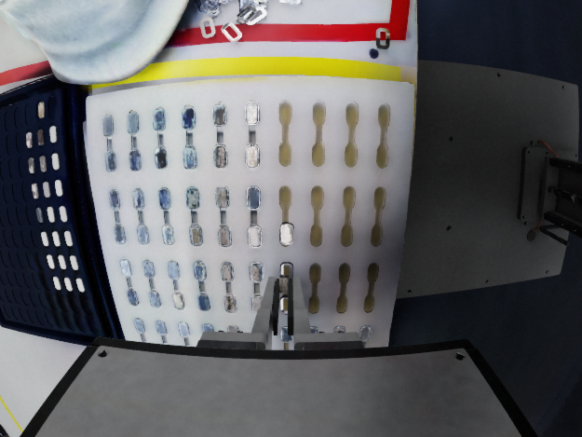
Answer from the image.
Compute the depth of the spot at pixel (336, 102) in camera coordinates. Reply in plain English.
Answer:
Close to 18.6 cm.
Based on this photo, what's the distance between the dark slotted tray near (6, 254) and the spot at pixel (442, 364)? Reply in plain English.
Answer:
That's roughly 36.8 cm.
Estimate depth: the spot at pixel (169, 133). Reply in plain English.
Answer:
About 19.3 cm.
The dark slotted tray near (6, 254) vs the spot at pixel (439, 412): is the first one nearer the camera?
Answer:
No.
